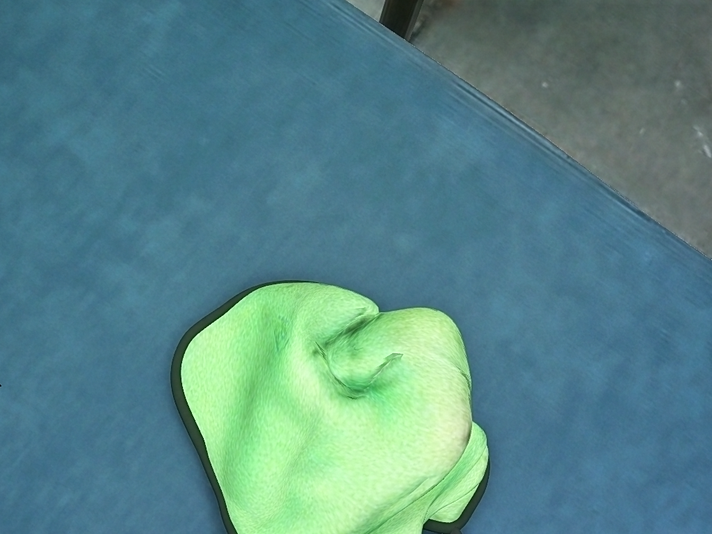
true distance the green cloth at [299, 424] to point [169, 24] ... 29.7 centimetres
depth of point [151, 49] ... 43.1 centimetres
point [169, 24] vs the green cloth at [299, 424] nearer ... the green cloth at [299, 424]
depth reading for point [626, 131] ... 137.3 centimetres
